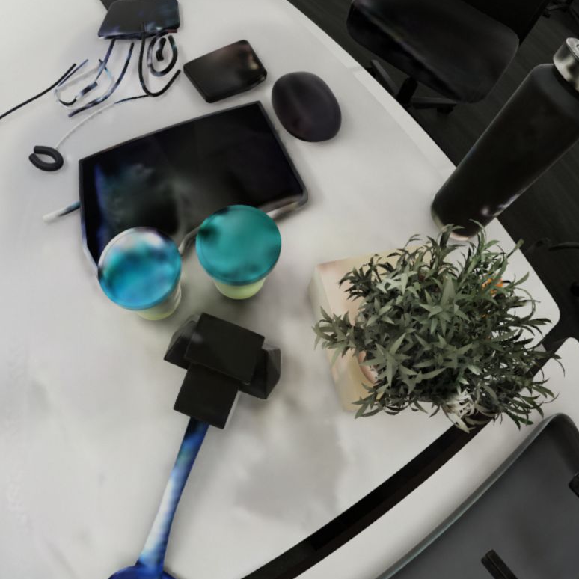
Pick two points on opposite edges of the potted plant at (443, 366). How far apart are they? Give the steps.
Real size ≈ 11.3 cm
Edges: (402, 249), (466, 431)
Apparent size = √((466 - 402)² + (431 - 249)²) = 193 px
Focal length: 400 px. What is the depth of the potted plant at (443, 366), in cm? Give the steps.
Distance = focal length · real size / apparent size = 400 · 11.3 / 193 = 23.4 cm
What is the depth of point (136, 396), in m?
0.340
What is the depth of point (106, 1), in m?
0.487
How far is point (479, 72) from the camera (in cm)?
91.4
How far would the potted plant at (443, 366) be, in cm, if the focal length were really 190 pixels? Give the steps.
Distance = focal length · real size / apparent size = 190 · 11.3 / 193 = 11.1 cm
